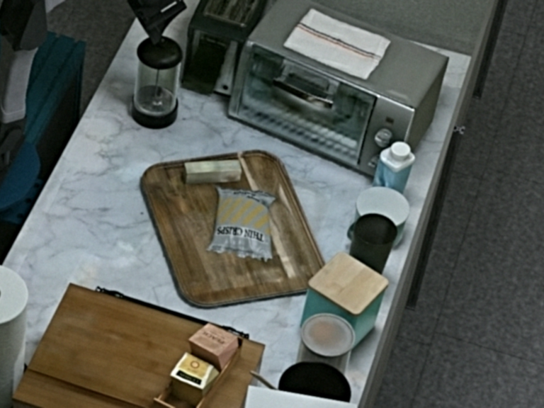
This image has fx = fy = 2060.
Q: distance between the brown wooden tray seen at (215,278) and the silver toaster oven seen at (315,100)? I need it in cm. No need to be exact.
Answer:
45
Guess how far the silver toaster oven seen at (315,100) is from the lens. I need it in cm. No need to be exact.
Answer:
433
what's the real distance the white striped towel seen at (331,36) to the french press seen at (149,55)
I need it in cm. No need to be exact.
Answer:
39
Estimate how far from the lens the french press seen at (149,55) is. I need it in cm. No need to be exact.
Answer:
433
